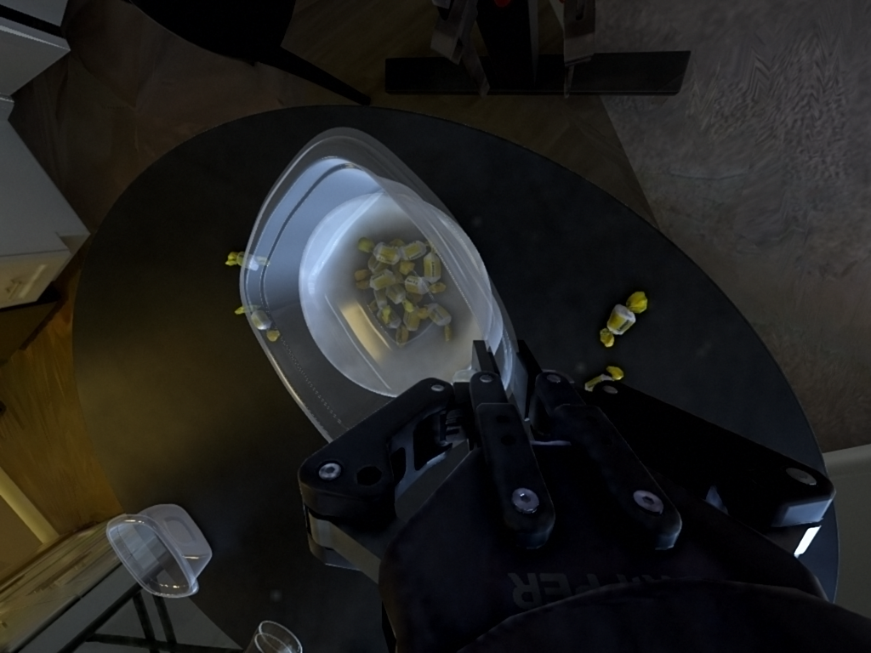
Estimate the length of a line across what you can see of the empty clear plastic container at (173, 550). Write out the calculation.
True span: about 16.6 cm
Edges: (138, 512), (193, 594)
Apparent span = sqrt((193 - 138)^2 + (594 - 512)^2) = 99 px
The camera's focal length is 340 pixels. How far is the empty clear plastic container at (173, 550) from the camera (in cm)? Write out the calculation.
Depth = focal length * true span / apparent span = 340 * 16.6 / 99 = 57.0 cm
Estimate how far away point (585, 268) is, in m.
0.285
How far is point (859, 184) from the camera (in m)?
0.749
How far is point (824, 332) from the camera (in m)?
0.851
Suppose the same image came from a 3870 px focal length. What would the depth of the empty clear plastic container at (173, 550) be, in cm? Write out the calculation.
Depth = focal length * true span / apparent span = 3870 * 16.6 / 99 = 648.9 cm
